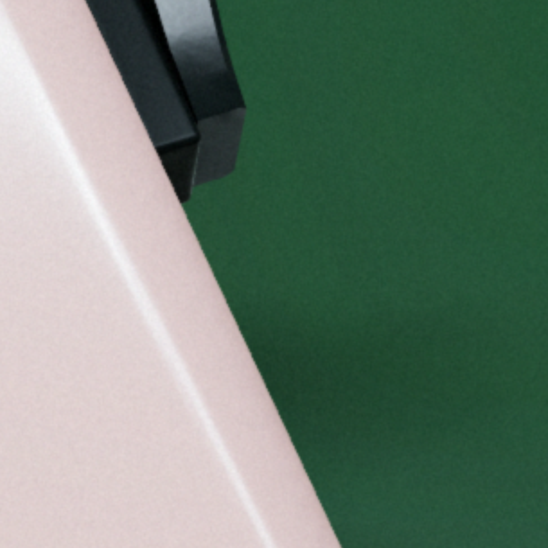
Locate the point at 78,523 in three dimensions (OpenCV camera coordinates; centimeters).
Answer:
(-2.2, 2.8, 35.1)

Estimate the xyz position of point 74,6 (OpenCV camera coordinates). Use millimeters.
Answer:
(-24, -33, 375)

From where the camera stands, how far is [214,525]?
13.84 inches

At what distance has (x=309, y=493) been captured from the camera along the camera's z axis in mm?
359

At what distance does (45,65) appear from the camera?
36.7cm

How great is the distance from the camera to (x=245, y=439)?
0.356m

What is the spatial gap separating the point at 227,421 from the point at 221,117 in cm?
5.9

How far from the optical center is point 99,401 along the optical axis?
35.5 centimetres

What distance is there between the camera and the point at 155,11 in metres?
0.404

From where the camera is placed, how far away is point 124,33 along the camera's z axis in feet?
1.326

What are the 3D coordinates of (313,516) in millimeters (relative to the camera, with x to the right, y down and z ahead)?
(5, 28, 357)

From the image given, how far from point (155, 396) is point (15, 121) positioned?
0.037 meters

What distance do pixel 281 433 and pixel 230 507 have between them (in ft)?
0.043

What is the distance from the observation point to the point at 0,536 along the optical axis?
0.350m

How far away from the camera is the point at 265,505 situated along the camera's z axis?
1.159 ft

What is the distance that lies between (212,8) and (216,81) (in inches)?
0.40
